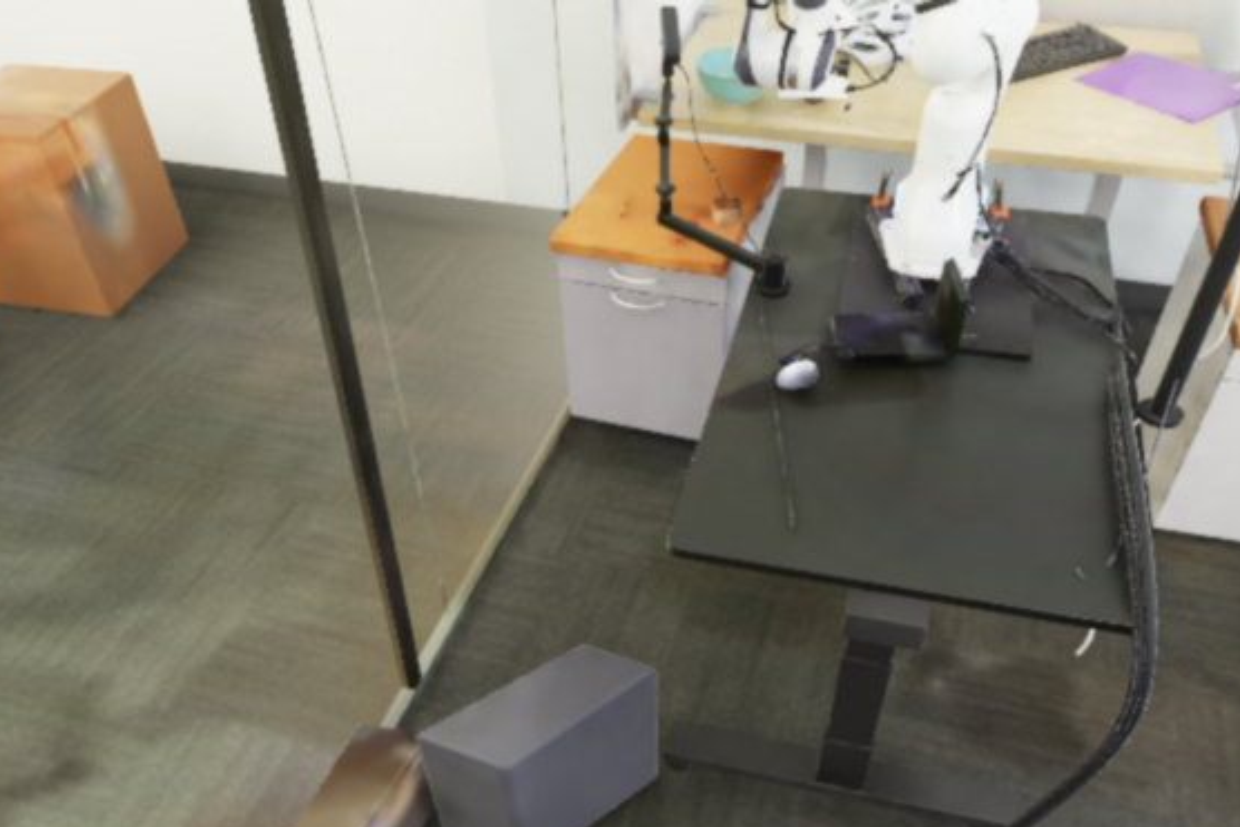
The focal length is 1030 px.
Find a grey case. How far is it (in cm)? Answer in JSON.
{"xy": [596, 743], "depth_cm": 165.9}
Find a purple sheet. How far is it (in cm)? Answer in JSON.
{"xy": [1192, 85], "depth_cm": 215.5}
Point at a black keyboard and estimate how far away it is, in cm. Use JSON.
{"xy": [1058, 45], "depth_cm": 229.8}
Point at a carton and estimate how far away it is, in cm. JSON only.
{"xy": [362, 783], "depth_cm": 167.9}
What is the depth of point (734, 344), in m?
1.643
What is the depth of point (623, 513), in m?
2.382
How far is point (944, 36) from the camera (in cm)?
147.4
